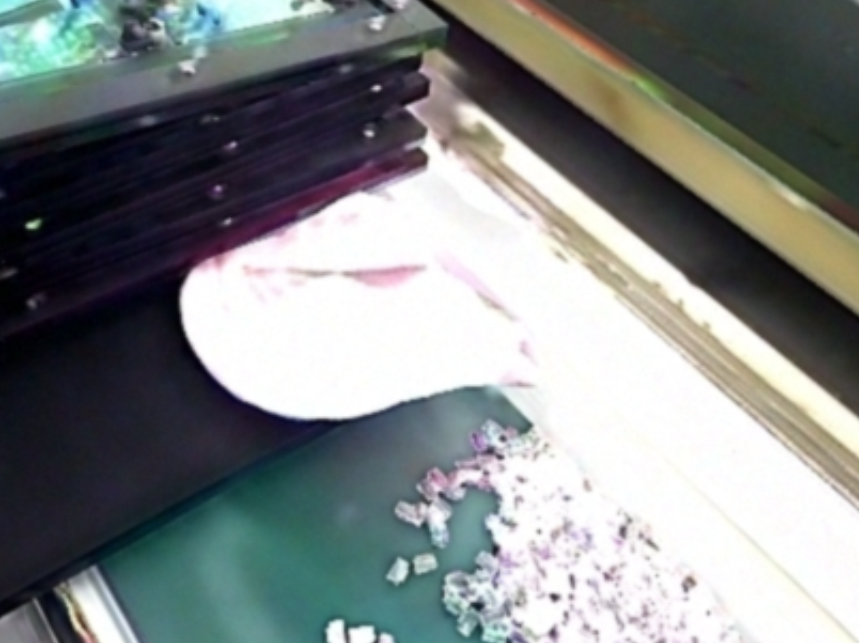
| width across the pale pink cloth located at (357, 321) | 14 centimetres |
